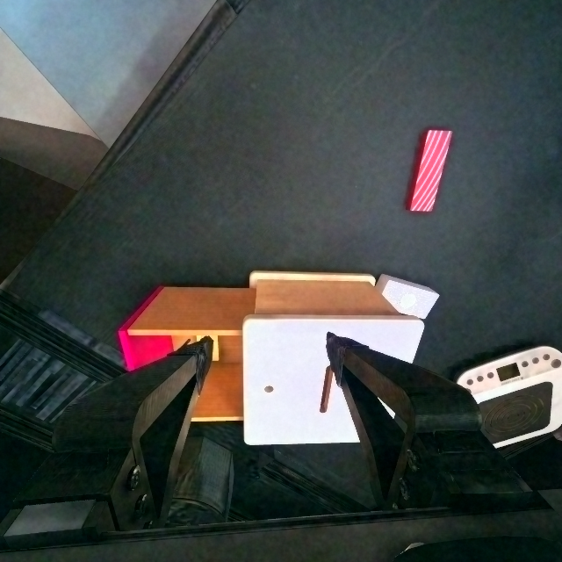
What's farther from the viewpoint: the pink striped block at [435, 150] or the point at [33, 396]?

the point at [33, 396]

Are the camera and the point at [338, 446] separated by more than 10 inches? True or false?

true

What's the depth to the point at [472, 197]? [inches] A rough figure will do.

11 inches

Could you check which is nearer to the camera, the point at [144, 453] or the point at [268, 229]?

the point at [144, 453]

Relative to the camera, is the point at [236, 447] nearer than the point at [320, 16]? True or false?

false

